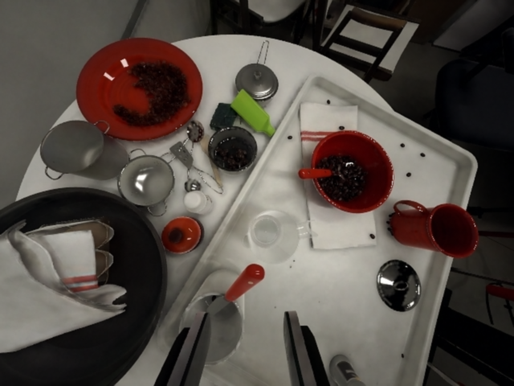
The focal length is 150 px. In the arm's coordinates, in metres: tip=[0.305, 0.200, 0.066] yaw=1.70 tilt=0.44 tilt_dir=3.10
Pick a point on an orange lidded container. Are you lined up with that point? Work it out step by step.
Orange lidded container: pixel (181, 238)
Spot straight below the gripper: (246, 284)
Gap right in the picture ≈ -0.109 m
Gap up in the picture ≈ 0.027 m
Picture right, in the arm's axes = (cos(yaw), sin(yaw)) = (cos(1.70), sin(1.70)) = (-0.129, 0.992)
Picture up, in the arm's axes = (-sin(yaw), cos(yaw)) = (-0.992, -0.129)
Move = gap right × picture right + gap up × picture up = -0.109 × (-0.129, 0.992) + 0.027 × (-0.992, -0.129) = (-0.013, -0.112) m
Goal = tip + move = (0.305, 0.200) + (-0.013, -0.112) = (0.292, 0.088) m
Distance to move = √((-0.013)² + (-0.112)²) = 0.113 m
Lined up (within 0.02 m)? 0.113 ≥ 0.02, so no
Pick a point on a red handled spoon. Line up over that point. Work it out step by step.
Red handled spoon: pixel (302, 175)
Spot straight below the gripper: (246, 284)
Gap right in the picture ≈ 0.088 m
Gap up in the picture ≈ 0.129 m
Picture right, in the arm's axes = (cos(yaw), sin(yaw)) = (cos(1.70), sin(1.70)) = (-0.129, 0.992)
Picture up, in the arm's axes = (-sin(yaw), cos(yaw)) = (-0.992, -0.129)
Move = gap right × picture right + gap up × picture up = 0.088 × (-0.129, 0.992) + 0.129 × (-0.992, -0.129) = (-0.139, 0.071) m
Goal = tip + move = (0.305, 0.200) + (-0.139, 0.071) = (0.166, 0.271) m
Distance to move = √((-0.139)² + 0.071²) = 0.156 m
Lined up to begin with (within 0.02 m)? 0.156 ≥ 0.02, so no
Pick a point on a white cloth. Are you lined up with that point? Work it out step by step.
White cloth: pixel (60, 286)
Spot straight below the gripper: (246, 284)
Gap right in the picture ≈ -0.244 m
Gap up in the picture ≈ -0.029 m
Picture right, in the arm's axes = (cos(yaw), sin(yaw)) = (cos(1.70), sin(1.70)) = (-0.129, 0.992)
Picture up, in the arm's axes = (-sin(yaw), cos(yaw)) = (-0.992, -0.129)
Move = gap right × picture right + gap up × picture up = -0.244 × (-0.129, 0.992) + (-0.029) × (-0.992, -0.129) = (0.060, -0.238) m
Goal = tip + move = (0.305, 0.200) + (0.060, -0.238) = (0.365, -0.038) m
Distance to move = √(0.060² + (-0.238)²) = 0.245 m
Lined up (within 0.02 m)? 0.245 ≥ 0.02, so no
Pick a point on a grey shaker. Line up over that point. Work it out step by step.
Grey shaker: pixel (338, 363)
Spot straight below the gripper: (246, 284)
Gap right in the picture ≈ 0.169 m
Gap up in the picture ≈ -0.193 m
Picture right, in the arm's axes = (cos(yaw), sin(yaw)) = (cos(1.70), sin(1.70)) = (-0.129, 0.992)
Picture up, in the arm's axes = (-sin(yaw), cos(yaw)) = (-0.992, -0.129)
Move = gap right × picture right + gap up × picture up = 0.169 × (-0.129, 0.992) + (-0.193) × (-0.992, -0.129) = (0.170, 0.193) m
Goal = tip + move = (0.305, 0.200) + (0.170, 0.193) = (0.475, 0.393) m
Distance to move = √(0.170² + 0.193²) = 0.257 m
Lined up to begin with (within 0.02 m)? 0.257 ≥ 0.02, so no
